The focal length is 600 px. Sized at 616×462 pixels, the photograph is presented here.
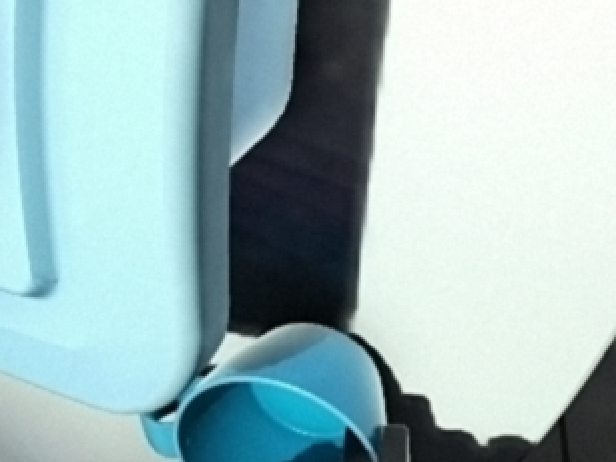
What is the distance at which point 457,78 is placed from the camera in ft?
0.49

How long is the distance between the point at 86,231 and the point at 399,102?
104mm

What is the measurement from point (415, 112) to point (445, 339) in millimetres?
70

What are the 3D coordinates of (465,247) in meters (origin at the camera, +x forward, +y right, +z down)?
(0.166, 0.045, 0.005)

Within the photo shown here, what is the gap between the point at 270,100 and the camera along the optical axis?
5.44 inches

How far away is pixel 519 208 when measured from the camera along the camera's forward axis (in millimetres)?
157

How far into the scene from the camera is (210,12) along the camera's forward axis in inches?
2.66

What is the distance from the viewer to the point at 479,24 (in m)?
0.14

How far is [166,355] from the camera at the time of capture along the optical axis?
8.1 cm

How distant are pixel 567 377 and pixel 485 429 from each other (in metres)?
0.03

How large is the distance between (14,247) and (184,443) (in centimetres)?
10.1

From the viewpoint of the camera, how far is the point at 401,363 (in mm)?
186

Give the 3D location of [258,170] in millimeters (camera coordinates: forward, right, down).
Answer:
(177, -15, -18)

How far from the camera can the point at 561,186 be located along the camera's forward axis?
0.15 m

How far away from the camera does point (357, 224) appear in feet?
0.57

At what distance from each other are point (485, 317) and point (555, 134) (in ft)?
0.19

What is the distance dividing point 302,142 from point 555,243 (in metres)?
0.08

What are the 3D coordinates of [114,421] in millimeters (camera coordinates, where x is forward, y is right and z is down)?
(238, -85, 80)
